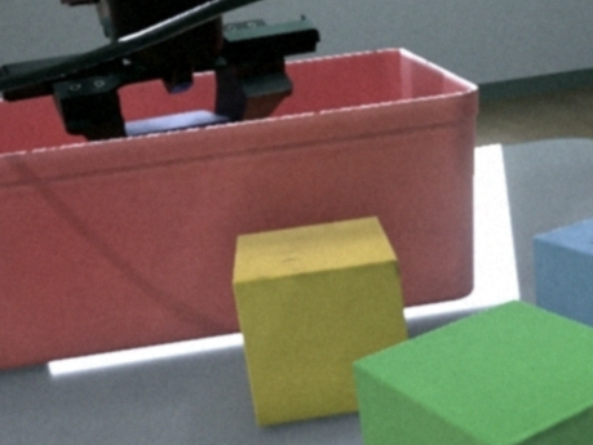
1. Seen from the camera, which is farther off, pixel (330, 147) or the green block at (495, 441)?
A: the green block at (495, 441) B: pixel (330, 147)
B
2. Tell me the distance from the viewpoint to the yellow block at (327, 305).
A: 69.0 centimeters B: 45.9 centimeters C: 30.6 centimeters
C
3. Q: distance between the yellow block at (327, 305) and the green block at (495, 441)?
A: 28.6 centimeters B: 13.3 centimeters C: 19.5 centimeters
B
